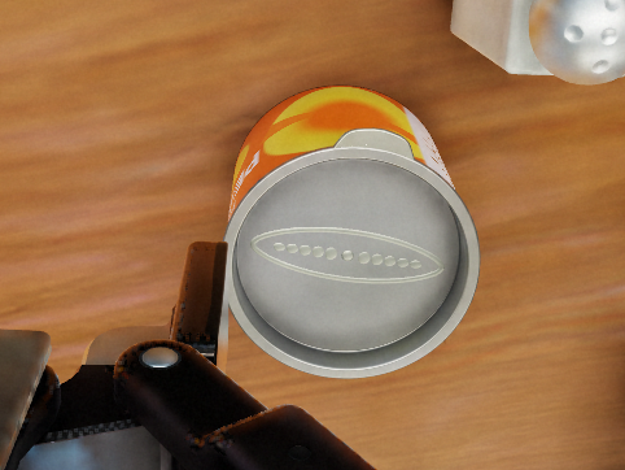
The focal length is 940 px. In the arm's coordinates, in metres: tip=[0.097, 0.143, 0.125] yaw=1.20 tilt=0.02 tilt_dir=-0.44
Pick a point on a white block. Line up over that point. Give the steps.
White block: pixel (588, 13)
Where the gripper would land: (403, 169)
Offset right in the picture ≈ 0.031 m
Offset up in the picture ≈ 0.043 m
Picture right, in the arm's axes = (cos(yaw), sin(yaw)) = (cos(1.20), sin(1.20)) = (0.362, 0.932)
Picture up, in the arm's axes = (-sin(yaw), cos(yaw)) = (-0.932, 0.362)
Move = offset right × picture right + offset up × picture up = 0.031 × (0.362, 0.932) + 0.043 × (-0.932, 0.362) = (-0.029, 0.044) m
New position = tip + move = (0.097, 0.143) + (-0.029, 0.044) = (0.068, 0.187) m
Distance to move = √((-0.029)² + 0.044²) = 0.053 m
Lined up to begin with (within 0.02 m)? 0.053 ≥ 0.02, so no
